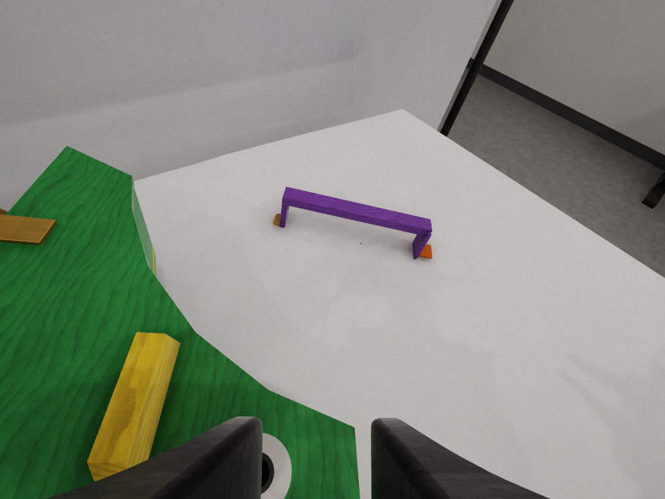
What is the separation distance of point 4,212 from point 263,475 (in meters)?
0.188

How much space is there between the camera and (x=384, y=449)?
0.059 m

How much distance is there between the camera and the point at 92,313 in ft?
0.476

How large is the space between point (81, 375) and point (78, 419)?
17mm

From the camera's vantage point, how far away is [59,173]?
0.194 metres

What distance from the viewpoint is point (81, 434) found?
11.7cm

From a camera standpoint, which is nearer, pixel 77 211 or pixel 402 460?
pixel 402 460

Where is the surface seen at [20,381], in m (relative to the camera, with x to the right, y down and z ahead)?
(-0.116, 0.049, 0.123)

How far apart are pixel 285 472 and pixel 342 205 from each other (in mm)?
261

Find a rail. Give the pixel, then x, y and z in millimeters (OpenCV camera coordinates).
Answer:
(401, 223), at (72, -27, 346)

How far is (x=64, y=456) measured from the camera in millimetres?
112

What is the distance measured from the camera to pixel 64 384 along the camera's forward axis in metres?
0.125

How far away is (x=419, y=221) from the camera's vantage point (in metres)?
0.354

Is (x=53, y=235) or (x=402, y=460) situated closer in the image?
(x=402, y=460)

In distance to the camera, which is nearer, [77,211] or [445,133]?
[77,211]

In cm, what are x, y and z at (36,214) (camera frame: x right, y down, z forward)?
(-15.4, -1.8, 17.3)

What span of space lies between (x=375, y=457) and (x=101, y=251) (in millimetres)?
164

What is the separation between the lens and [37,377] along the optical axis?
0.125 meters
